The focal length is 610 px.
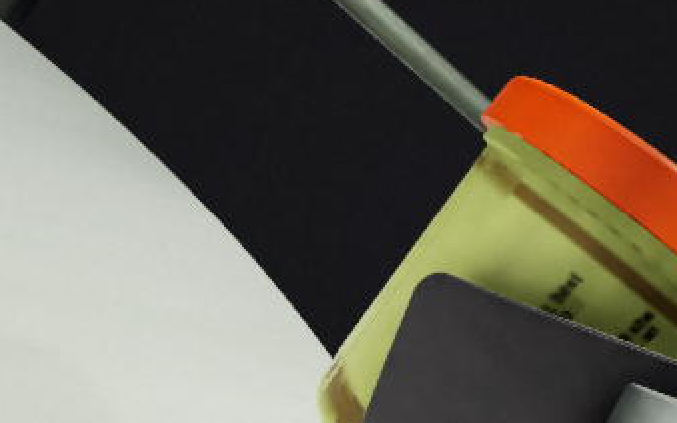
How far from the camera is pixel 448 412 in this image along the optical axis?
0.210 feet

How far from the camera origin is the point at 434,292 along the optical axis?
0.219 feet

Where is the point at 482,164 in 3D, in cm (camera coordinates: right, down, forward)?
(2.1, -0.6, 8.3)

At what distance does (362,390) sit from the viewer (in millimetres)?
81

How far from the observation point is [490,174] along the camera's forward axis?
7.9 centimetres

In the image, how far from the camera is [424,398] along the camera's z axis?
0.066 metres

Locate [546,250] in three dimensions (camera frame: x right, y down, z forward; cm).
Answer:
(2.5, 0.5, 6.9)

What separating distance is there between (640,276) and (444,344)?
0.024 meters

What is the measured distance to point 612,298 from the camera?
0.066 metres

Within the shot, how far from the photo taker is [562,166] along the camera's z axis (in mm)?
69

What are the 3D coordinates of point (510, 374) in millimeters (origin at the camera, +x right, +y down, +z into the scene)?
(19, 17, 62)

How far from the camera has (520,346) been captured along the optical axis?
0.202ft

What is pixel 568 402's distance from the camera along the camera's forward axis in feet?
0.192

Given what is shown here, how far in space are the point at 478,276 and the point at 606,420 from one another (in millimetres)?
23
